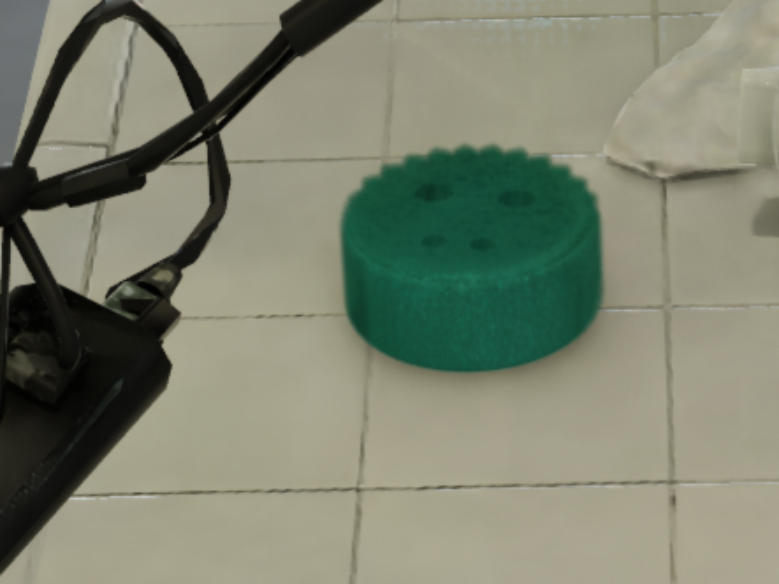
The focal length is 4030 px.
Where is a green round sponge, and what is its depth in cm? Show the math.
Position in the image: (479, 271)
Edges: (339, 261), (604, 253)
Span in the image = √((604 - 339)² + (261 - 253)²) = 265 px
True span ≈ 10.0 cm
Distance = focal length × true span / span in the image = 4030 × 10.0 / 265 = 152.1 cm
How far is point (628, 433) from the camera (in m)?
1.475
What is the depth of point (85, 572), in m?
1.408
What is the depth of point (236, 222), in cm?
160.0
